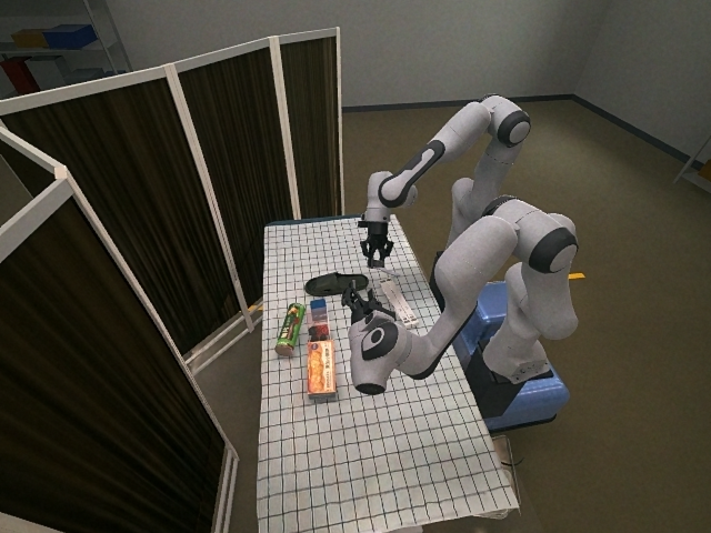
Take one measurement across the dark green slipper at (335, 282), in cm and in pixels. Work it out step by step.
Real size ≈ 27.2 cm
Endpoints: (304, 289), (366, 277)
Size in the image = √((366 − 304)² + (289 − 277)²) = 63 px
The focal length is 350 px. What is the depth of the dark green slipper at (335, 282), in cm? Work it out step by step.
Distance from the camera = focal length × real size / size in the image = 350 × 27.2 / 63 = 151.1 cm
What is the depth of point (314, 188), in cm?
205.3
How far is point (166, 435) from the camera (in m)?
0.97
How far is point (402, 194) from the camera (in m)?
1.11
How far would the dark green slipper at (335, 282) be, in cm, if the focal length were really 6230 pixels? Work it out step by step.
Distance from the camera = focal length × real size / size in the image = 6230 × 27.2 / 63 = 2689.8 cm
